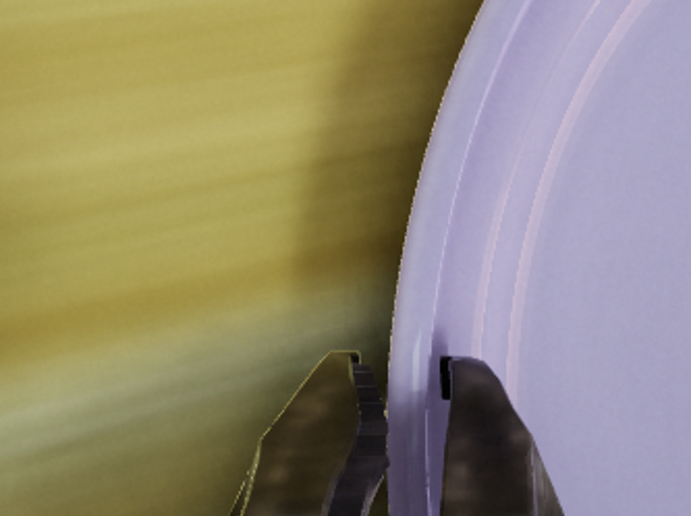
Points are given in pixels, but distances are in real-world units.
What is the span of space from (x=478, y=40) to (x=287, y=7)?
29mm

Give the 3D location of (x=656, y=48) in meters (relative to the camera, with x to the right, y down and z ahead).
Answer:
(0.042, -0.028, 0.154)

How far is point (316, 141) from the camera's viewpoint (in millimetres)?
143

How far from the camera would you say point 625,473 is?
15.3 centimetres

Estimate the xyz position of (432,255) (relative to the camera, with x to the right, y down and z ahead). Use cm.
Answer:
(0.9, 0.0, 12.1)

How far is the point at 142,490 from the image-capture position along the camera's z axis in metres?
0.136

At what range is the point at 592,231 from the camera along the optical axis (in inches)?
5.92

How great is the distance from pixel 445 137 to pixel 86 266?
0.043m

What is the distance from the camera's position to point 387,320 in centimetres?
14.6

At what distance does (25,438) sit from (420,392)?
0.043 metres

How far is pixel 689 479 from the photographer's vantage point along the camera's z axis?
0.514 feet

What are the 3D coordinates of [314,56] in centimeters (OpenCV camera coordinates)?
(-0.4, -2.5, 14.2)

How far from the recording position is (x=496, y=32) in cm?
12.3

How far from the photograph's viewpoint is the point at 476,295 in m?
0.135

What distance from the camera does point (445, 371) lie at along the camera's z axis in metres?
0.127
